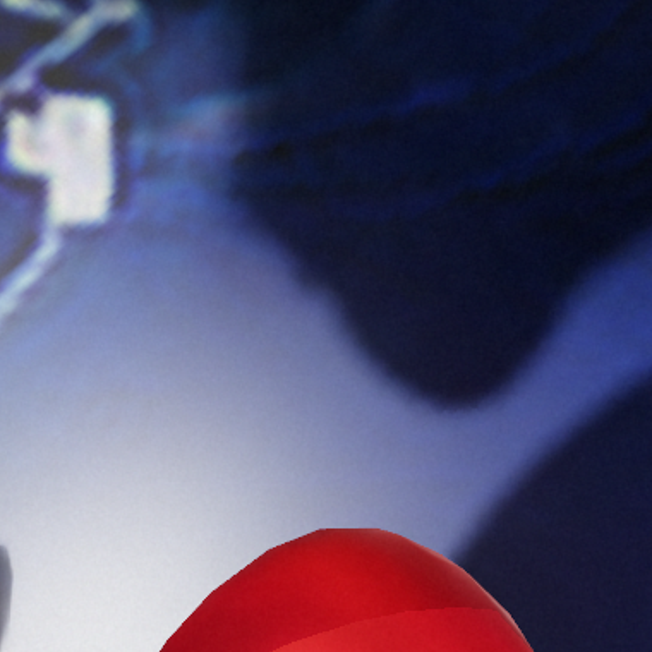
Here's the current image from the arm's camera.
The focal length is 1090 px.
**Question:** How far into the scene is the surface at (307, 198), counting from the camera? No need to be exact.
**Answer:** Its depth is about 7 in.

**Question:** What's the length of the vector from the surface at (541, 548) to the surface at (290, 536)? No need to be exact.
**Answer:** I'd say 2 in.

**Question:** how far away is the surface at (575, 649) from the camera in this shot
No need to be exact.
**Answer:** Its depth is about 8 in.

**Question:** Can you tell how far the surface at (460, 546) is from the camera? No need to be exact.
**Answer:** 8 in or so.

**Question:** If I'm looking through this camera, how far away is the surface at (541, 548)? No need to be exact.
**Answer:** Roughly 8 in from the viewpoint.

